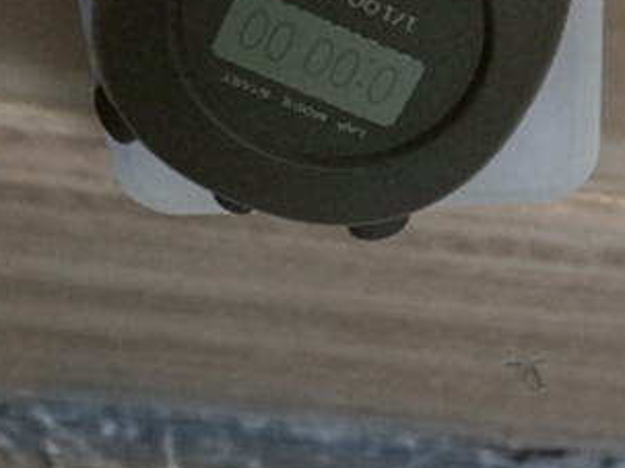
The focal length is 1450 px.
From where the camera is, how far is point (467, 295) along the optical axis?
277 millimetres

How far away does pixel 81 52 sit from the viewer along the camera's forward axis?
0.25m

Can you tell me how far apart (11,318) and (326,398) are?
64mm

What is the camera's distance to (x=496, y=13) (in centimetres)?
18.7

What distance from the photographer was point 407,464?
305mm

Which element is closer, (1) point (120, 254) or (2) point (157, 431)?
(1) point (120, 254)

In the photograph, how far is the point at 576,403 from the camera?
292 millimetres

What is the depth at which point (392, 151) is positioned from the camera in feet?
0.66

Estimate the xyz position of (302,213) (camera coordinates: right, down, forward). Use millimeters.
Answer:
(-1, -3, 211)

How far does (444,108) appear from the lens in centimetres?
19.8

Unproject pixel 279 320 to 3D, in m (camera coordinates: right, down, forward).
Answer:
(-0.006, 0.017, 0.284)

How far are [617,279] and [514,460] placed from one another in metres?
0.05

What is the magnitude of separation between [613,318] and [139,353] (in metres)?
0.09

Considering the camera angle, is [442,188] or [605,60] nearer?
[442,188]

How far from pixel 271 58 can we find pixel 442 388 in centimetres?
11.6

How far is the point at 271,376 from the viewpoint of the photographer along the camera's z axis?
11.53 inches

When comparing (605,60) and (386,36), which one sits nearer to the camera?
(386,36)

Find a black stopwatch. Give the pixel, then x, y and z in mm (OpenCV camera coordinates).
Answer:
(351,77), at (5, -21, 196)
